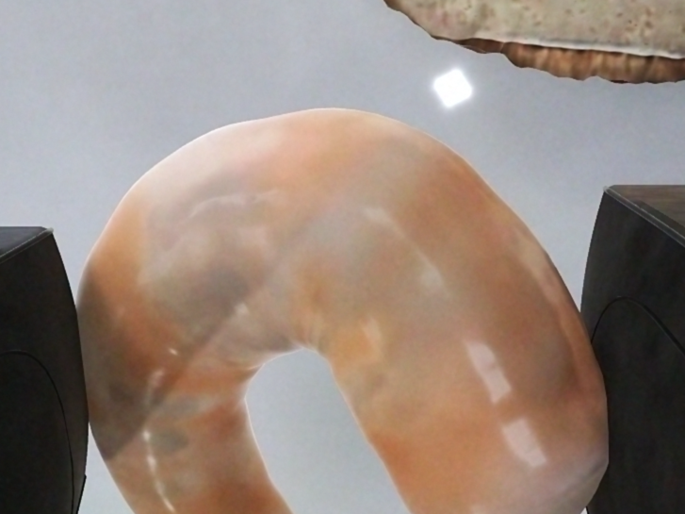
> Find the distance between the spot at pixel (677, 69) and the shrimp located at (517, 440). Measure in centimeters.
12.7 centimeters
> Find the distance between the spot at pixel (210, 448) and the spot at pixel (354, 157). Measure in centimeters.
2.7 centimeters
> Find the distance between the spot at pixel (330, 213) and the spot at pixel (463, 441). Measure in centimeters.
1.5 centimeters
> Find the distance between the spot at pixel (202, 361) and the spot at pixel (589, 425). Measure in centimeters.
2.6 centimeters
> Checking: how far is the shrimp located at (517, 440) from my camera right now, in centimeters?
6.4 centimeters
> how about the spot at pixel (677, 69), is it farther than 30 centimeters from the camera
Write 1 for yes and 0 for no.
0
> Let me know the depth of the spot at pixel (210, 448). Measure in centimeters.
8.2 centimeters
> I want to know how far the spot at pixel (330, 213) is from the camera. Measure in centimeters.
6.7 centimeters
